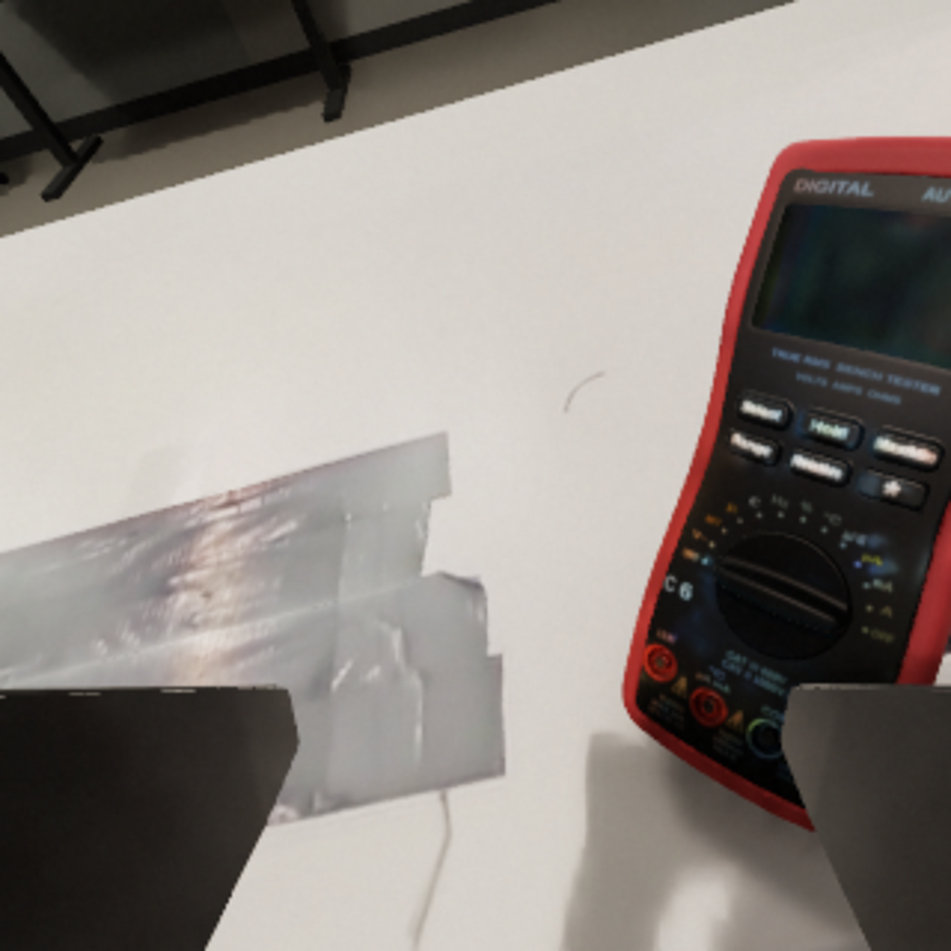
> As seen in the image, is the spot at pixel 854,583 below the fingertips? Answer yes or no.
No.
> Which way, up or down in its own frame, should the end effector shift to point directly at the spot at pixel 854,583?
In the end effector's frame, the vertical direction toward the spot at pixel 854,583 is down.
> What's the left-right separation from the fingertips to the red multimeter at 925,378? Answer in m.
The lateral shift required before the jaws line up with the red multimeter at 925,378 is 0.089 m right.
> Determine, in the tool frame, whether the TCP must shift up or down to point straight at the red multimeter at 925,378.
In the gripper's frame, the vertical direction toward the red multimeter at 925,378 is up.
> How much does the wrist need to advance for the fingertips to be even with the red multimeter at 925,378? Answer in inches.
The approach-axis offset between the TCP and the red multimeter at 925,378 is 2.9 in.
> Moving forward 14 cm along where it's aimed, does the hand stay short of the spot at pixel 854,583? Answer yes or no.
No
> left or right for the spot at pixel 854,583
Relative to the end effector, the spot at pixel 854,583 falls on the right.
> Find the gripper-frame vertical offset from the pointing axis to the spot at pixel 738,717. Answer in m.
The up/down move of the end effector in its own frame that lines it up with the spot at pixel 738,717 is 0.067 m down.
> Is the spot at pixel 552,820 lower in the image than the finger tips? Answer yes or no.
Yes.
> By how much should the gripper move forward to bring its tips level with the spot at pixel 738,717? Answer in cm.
For the fingertips to be even with the spot at pixel 738,717, the arm must advance 6.6 cm.
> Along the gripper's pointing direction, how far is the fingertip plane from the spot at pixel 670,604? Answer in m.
The fingertips would come level with the spot at pixel 670,604 after a forward move of 0.087 m.
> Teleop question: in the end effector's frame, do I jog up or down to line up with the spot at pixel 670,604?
To aim directly at the spot at pixel 670,604, the end effector must shift, in its own frame, down.
